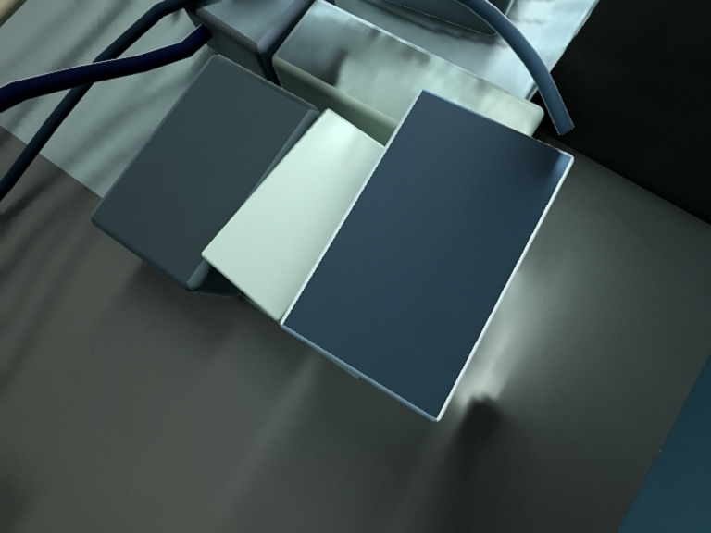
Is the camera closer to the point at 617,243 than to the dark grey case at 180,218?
No.
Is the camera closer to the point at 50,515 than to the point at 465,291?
No.
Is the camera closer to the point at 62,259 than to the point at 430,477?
No.
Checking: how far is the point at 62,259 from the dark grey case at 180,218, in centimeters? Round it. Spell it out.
Eight centimetres.
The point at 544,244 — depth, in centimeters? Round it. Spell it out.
Twelve centimetres.
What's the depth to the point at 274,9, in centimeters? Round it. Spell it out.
Twelve centimetres.
